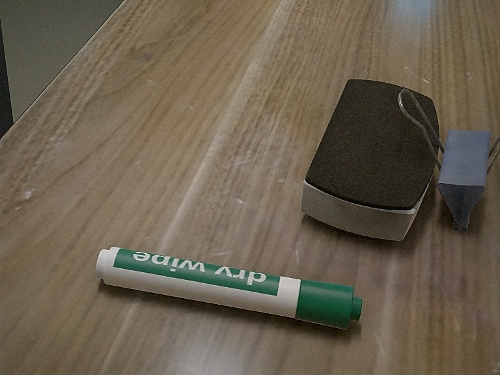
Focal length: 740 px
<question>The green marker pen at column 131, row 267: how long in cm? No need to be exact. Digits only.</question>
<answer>12</answer>
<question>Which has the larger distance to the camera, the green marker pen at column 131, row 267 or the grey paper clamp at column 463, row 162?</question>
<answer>grey paper clamp</answer>
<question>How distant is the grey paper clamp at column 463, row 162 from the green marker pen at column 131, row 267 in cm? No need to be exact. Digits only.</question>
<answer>18</answer>
